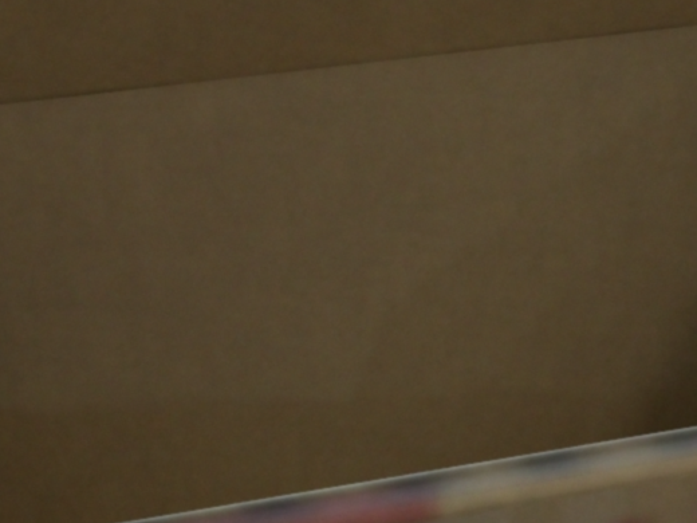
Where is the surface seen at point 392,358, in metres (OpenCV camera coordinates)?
(0.011, 0.025, 0.381)

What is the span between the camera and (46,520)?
15.40 inches

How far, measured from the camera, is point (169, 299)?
35.1 cm

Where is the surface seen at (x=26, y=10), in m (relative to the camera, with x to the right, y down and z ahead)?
(-0.064, -0.050, 0.290)

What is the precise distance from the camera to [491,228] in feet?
1.18

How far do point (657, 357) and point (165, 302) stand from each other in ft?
0.46

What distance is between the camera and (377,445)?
40.1cm

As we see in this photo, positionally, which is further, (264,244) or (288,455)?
(288,455)

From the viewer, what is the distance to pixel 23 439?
0.37m

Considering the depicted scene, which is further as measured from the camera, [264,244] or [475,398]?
[475,398]

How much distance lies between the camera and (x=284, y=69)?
0.32 meters

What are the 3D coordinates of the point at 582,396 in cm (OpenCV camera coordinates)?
(6.5, 3.7, 40.6)

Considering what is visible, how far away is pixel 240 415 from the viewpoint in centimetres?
38.2

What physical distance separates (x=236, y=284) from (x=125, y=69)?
68mm

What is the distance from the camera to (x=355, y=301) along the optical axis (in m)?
0.36

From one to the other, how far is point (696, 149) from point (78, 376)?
6.37 inches

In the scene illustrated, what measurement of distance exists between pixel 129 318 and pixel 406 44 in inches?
3.77

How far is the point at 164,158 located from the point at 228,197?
0.75 inches

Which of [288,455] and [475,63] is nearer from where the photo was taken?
[475,63]

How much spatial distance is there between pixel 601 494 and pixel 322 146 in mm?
254

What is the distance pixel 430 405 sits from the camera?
0.40 metres
